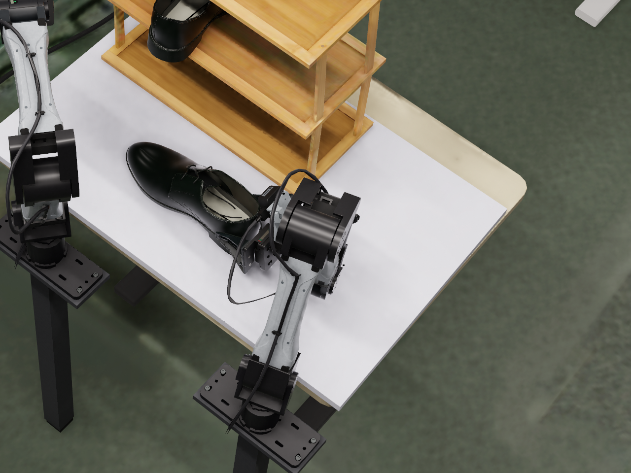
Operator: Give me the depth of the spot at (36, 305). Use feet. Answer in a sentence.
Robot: The spot at (36, 305) lies at roughly 8.5 ft from the camera.
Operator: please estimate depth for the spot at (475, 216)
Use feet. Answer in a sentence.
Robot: The z-distance from the camera to the spot at (475, 216) is 8.6 ft.
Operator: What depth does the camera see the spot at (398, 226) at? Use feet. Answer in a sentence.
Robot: From where the picture was taken, the spot at (398, 226) is about 8.5 ft away.
